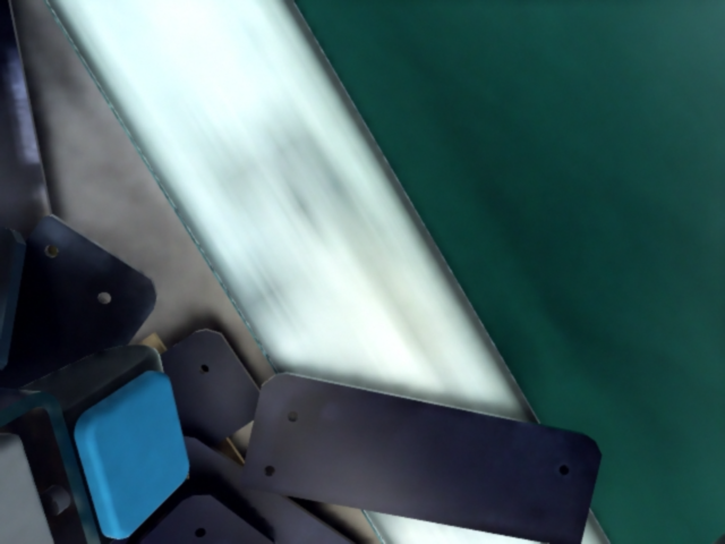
- From where this photo was taken, how far away is the dark cover plate at (523,474)? In metres, please. Digits only.
= 0.135
- Camera-to-spot at pixel (340,511) range? In metres, please. Digits only.
= 0.157
- Which is farther out, the spot at pixel (125,224) or the spot at pixel (619,452)?
= spot at pixel (619,452)
- How far away does the spot at pixel (164,129) sit from the point where this was shot? In metres, please. Digits only.
= 0.129
